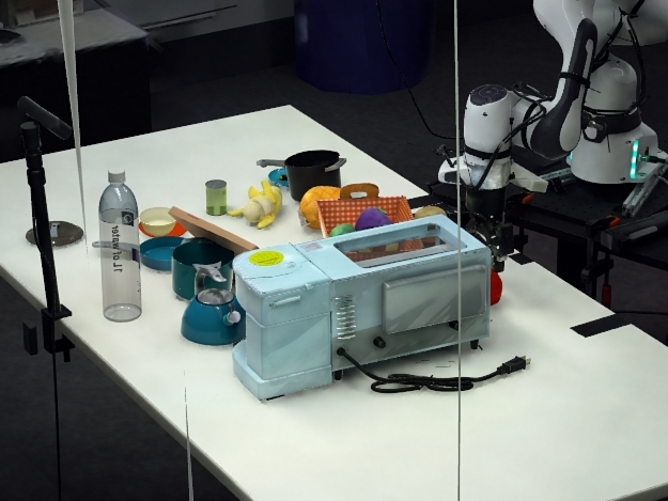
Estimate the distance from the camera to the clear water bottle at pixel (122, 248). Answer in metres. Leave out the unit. 4.6
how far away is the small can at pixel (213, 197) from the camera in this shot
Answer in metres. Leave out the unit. 5.1
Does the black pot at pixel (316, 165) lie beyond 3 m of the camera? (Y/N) Y
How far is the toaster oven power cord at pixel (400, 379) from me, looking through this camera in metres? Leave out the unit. 4.4
